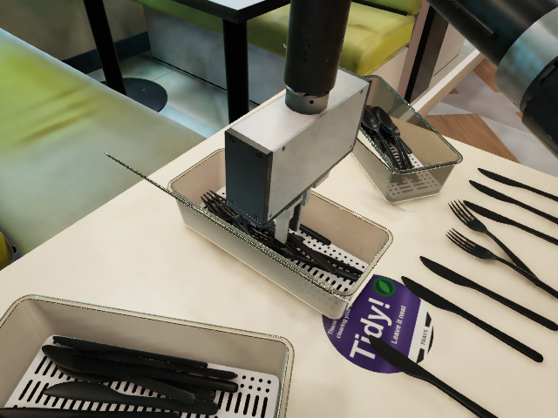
what is the distance from camera to point (487, 280) minus the distance to the black knife at (127, 359)
Roughly is fine.
Answer: 10 cm
Kindly provide the distance between the translucent cutlery tray at (417, 184) and the black knife at (127, 359). Roughly is fine.
Answer: 42 cm
Next, the distance between point (247, 84) and point (317, 141). Roughly is fine.
Answer: 106 cm
What depth would a depth sensor at the camera report for the translucent cutlery tray at (417, 184)? Roughly is fine.
Answer: 55 cm
Find the distance between point (317, 141) and the camera. Roughly is fine.
Answer: 35 cm
Seen from the camera, which is farther off, point (264, 312) or point (327, 10)?
Answer: Point (264, 312)
Depth estimate for point (330, 84), please. Roughly is fine.
Answer: 31 cm
What depth would a depth sensor at the camera report for point (247, 84)? Roughly is fine.
Answer: 133 cm
